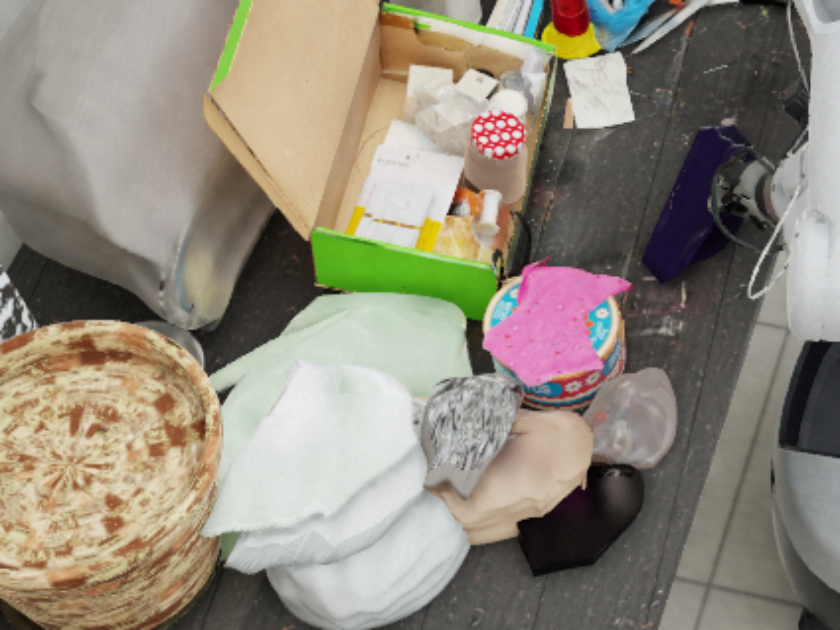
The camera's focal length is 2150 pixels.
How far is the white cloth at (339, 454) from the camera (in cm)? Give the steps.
Real size ≈ 21.3 cm
Opposite edges: (271, 566), (389, 375)
Apparent size = √((389 − 271)² + (566 − 375)²) = 225 px
Distance from the camera = focal length × real size ÷ apparent size = 2150 × 21.3 ÷ 225 = 203.5 cm
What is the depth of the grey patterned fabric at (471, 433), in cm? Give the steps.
Real size ≈ 8.2 cm
Opposite edges: (422, 414), (502, 446)
Apparent size = √((502 − 422)² + (446 − 414)²) = 86 px
Distance from the camera = focal length × real size ÷ apparent size = 2150 × 8.2 ÷ 86 = 205.0 cm
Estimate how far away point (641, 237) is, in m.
2.325
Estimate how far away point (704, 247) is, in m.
2.303
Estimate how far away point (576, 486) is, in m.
2.115
